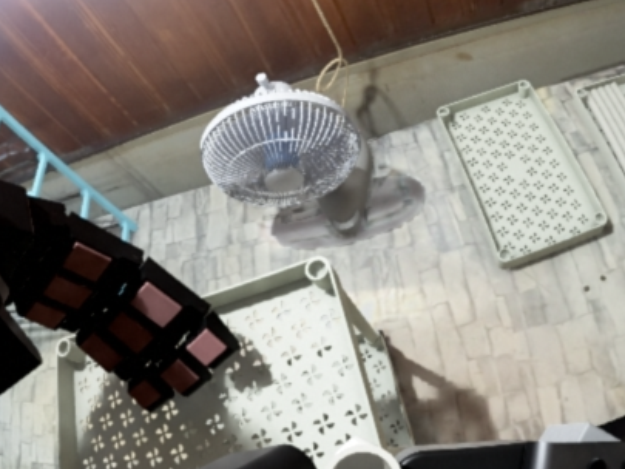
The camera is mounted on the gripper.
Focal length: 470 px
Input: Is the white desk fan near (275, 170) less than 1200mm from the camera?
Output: yes
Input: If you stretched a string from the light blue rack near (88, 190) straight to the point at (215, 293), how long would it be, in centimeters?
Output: approx 42.4cm
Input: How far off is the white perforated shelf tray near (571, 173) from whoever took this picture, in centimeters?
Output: 57.6cm.
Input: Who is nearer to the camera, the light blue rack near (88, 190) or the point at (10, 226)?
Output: I'd say the point at (10, 226).
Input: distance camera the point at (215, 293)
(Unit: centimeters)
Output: About 35.2cm.
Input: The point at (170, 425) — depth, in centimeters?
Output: Close to 33.7cm.
